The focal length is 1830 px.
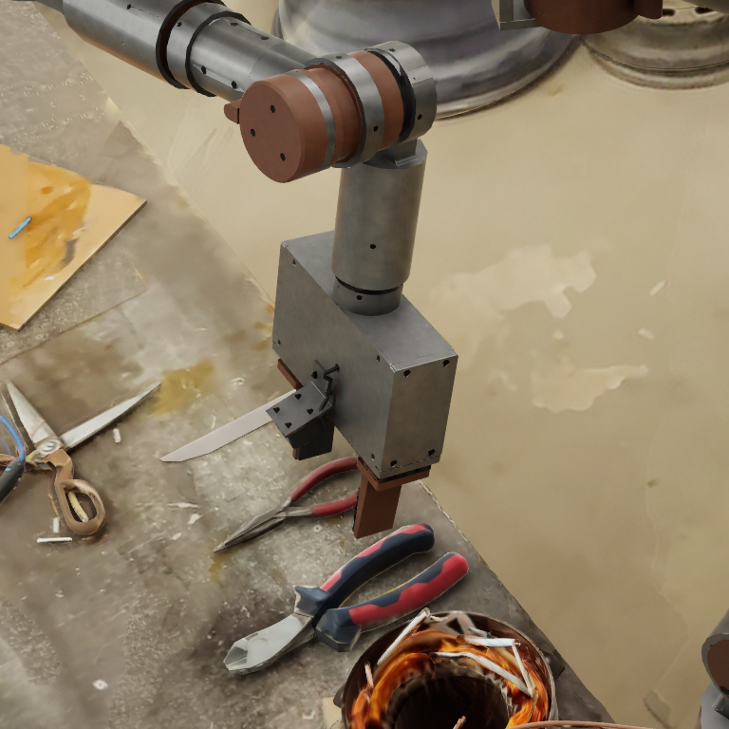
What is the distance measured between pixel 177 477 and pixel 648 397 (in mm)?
1386

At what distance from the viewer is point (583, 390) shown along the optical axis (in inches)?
104.79

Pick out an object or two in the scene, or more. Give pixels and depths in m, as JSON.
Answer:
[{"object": "red handled pliers", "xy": [252, 529], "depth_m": 1.303}, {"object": "scissors", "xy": [40, 429], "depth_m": 1.405}, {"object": "grey knife blade", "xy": [229, 429], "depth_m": 1.384}]

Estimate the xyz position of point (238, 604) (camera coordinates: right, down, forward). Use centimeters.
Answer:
(-8.7, 16.6, 126.5)

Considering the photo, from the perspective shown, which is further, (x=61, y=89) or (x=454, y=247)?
(x=454, y=247)

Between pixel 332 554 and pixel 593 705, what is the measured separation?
224 mm

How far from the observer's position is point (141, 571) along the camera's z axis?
1.30 meters

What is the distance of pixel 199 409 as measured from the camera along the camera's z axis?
1.41 metres

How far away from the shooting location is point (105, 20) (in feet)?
3.60

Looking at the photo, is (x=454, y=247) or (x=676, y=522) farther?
(x=454, y=247)

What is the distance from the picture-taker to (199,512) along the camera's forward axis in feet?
4.37

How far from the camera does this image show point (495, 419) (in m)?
2.65

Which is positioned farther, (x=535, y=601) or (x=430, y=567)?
(x=535, y=601)

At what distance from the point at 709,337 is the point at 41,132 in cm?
129.5

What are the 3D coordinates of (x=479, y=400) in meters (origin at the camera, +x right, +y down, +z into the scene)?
(0.169, 0.052, 2.682)

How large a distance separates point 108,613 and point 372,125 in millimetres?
463

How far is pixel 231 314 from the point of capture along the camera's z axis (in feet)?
4.85

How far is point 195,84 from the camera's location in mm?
1064
